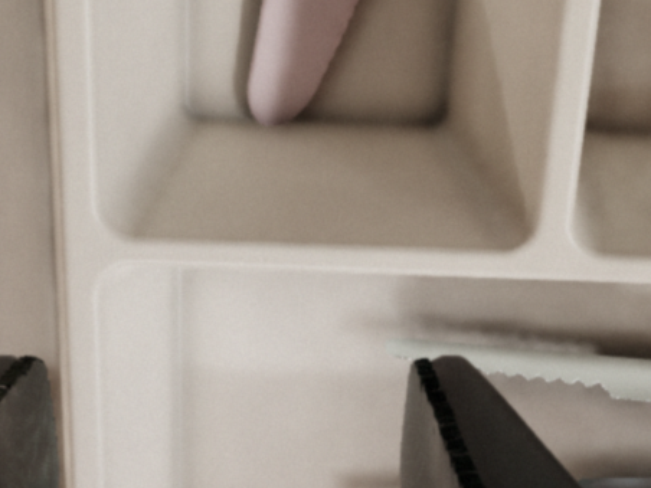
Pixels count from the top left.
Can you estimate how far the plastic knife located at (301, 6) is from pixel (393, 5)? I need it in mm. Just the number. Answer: 19
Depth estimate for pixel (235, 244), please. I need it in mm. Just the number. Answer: 213
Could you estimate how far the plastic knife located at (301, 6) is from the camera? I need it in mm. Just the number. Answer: 243
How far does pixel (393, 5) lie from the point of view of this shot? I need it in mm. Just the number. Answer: 247
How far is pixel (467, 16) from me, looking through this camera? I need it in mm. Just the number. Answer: 241
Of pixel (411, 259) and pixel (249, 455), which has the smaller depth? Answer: pixel (411, 259)
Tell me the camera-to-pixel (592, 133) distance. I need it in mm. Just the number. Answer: 255
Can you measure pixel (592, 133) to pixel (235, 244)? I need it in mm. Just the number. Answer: 85
